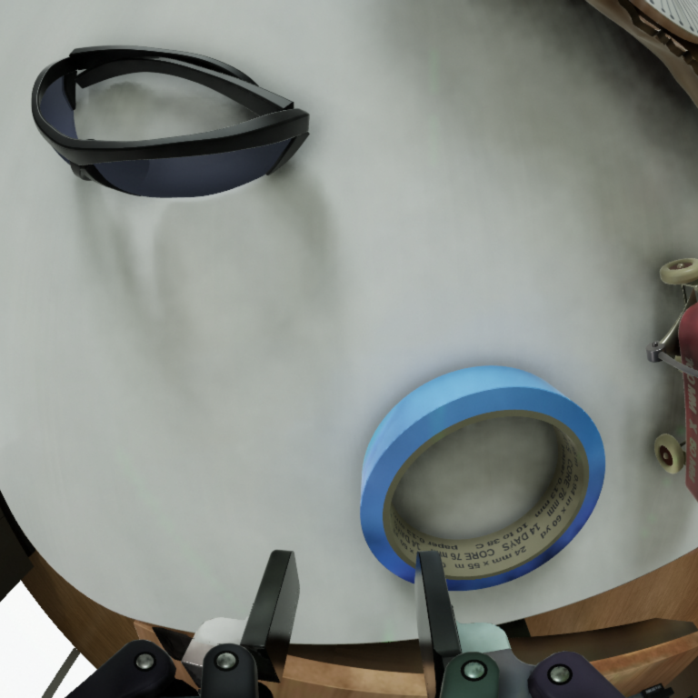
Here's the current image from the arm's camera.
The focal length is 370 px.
What is the depth gap between the gripper fingertips and the surface at (416, 276), along the approach direction only? [metres] No need to be exact. Leave out the unit. -> 0.05
whats the distance to the black sunglasses from the gripper fingers
[metres] No need to be exact. Leave out the unit. -> 0.13
How far do I shift left or right to line up with the surface at (416, 276)? [metres] No need to be exact. Leave out the unit. Use signs: + is right. -> 0.02
Operator here: in the gripper camera, should I jog up or down to aim at the surface at (416, 276)? -> up
Based on the wrist camera, what up or down move of the end effector aligns it with the surface at (385, 259)? [metres] No need to be exact. Leave out the unit. Count up as positive. -> 0.09
My fingers vs the surface at (385, 259): how far apart, left to right? [metres] No need to be exact. Leave out the unit. Use signs: + is right. -> 0.01
